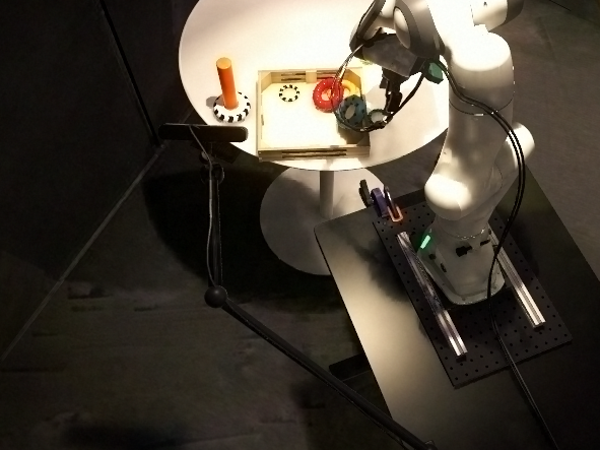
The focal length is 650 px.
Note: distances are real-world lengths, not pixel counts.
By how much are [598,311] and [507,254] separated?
245 millimetres

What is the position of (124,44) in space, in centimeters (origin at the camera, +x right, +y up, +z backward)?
(-68.6, 70.5, -253.7)

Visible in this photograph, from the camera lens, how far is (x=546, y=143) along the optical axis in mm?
3050

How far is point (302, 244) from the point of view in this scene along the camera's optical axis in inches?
111.43

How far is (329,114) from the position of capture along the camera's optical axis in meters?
1.838

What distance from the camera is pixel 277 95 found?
6.152ft

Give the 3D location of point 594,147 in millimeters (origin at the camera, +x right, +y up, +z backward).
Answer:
(1373, 360, -3030)

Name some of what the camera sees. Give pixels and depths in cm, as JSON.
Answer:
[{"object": "orange post", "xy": [240, 104], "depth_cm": 183.7}, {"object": "wooden box", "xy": [320, 135], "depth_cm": 180.4}, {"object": "big red ring", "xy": [321, 105], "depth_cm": 182.3}]

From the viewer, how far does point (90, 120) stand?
2.535 meters

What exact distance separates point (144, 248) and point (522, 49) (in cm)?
213.3

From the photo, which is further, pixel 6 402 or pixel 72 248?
pixel 72 248

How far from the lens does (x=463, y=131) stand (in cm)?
114.5

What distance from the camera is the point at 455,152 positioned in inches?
46.76

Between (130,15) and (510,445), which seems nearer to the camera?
(510,445)

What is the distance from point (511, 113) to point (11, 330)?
2.230 m

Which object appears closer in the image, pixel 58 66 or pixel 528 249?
pixel 528 249

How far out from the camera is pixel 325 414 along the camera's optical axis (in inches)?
98.15

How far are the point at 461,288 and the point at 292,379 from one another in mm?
1244
